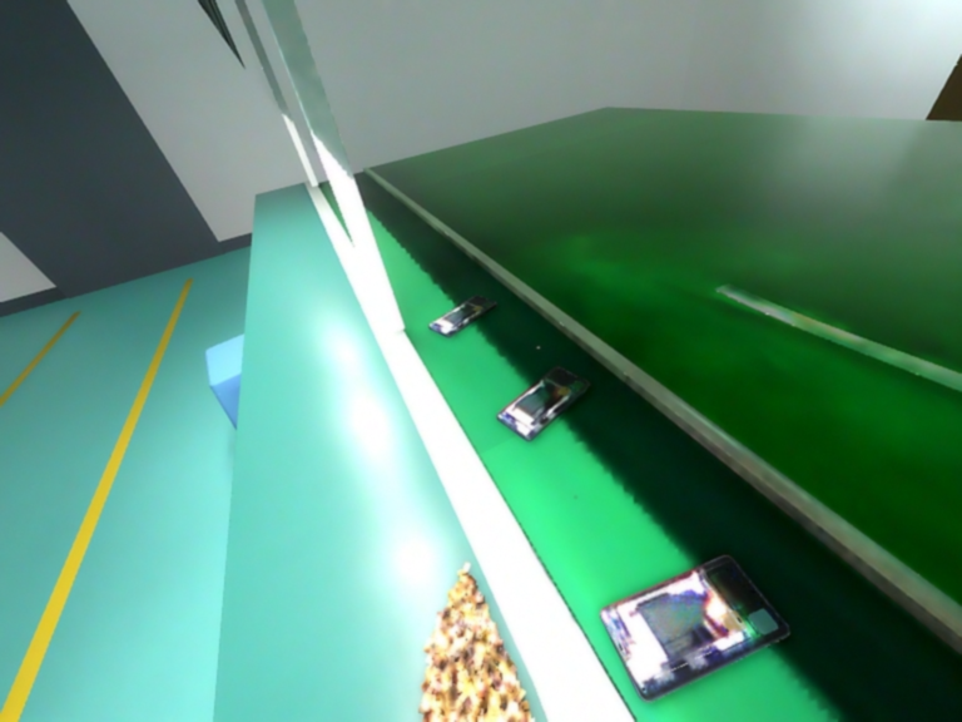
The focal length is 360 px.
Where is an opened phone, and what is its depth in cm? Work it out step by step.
Pixel: (646, 636)
Edge pixels: (620, 658), (758, 591)
Size in the image = √((758 - 620)² + (658 - 591)²) = 153 px
True size ≈ 16.6 cm
Depth = focal length × true size / size in the image = 360 × 16.6 / 153 = 39.1 cm
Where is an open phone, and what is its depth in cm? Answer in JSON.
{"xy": [553, 396], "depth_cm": 63.5}
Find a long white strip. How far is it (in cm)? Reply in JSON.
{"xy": [507, 555], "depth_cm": 43.0}
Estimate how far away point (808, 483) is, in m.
0.455
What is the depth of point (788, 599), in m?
0.382
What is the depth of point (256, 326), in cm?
94.8
